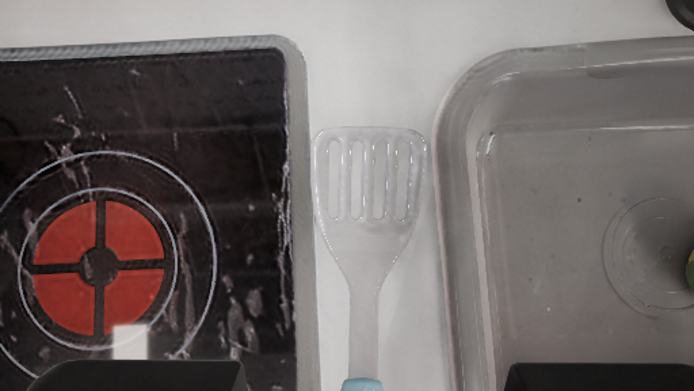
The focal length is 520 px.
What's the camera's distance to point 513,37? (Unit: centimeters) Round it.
about 22 centimeters
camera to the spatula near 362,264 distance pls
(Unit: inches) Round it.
about 6 inches
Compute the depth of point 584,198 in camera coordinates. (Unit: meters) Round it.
about 0.27 meters
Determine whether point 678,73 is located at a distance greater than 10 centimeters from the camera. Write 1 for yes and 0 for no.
1
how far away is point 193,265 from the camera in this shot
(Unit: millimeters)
about 199 millimeters
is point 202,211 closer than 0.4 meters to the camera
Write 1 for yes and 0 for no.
1
